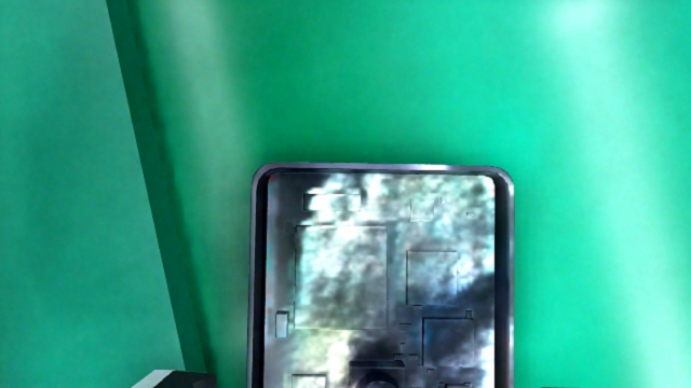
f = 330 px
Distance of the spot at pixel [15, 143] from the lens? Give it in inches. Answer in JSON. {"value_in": 3.9}
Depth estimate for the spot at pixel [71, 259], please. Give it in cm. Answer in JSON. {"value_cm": 9.8}
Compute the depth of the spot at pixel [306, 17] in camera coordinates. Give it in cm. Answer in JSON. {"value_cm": 11.4}
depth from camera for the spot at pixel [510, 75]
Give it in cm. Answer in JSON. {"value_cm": 11.5}
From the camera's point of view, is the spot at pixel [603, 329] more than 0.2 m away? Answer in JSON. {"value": false}
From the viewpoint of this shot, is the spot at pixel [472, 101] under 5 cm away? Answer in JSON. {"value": false}
